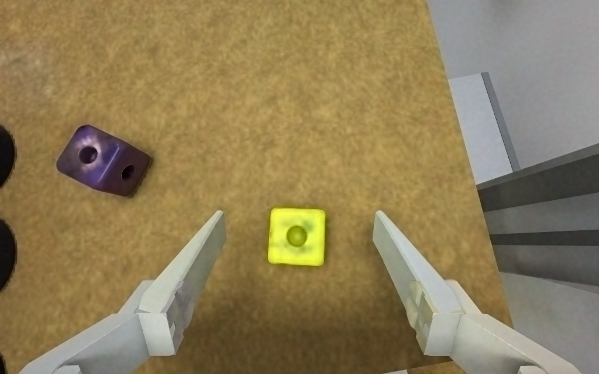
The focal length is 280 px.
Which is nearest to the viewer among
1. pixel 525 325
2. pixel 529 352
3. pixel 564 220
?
pixel 529 352

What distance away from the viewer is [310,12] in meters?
0.234

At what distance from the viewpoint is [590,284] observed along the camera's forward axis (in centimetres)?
16.4

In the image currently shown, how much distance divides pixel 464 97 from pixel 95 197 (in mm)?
758

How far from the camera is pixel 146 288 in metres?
0.092

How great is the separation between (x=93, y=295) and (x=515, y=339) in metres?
0.236

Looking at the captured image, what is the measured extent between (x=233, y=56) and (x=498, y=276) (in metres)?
0.255

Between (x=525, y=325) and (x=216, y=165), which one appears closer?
(x=216, y=165)

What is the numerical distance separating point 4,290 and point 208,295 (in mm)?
144

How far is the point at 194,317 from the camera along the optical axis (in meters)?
0.190

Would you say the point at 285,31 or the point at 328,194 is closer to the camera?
the point at 328,194

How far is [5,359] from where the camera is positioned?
0.187 m

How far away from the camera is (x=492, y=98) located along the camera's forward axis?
0.675 metres

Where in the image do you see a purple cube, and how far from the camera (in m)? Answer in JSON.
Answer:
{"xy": [107, 171], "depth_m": 0.175}

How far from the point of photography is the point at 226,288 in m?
0.193

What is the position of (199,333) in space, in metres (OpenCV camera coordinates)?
(-0.067, 0.098, 0.188)

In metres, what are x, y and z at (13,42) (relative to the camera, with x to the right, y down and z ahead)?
(-0.240, -0.121, 0.235)

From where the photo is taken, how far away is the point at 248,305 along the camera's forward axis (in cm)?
19.1
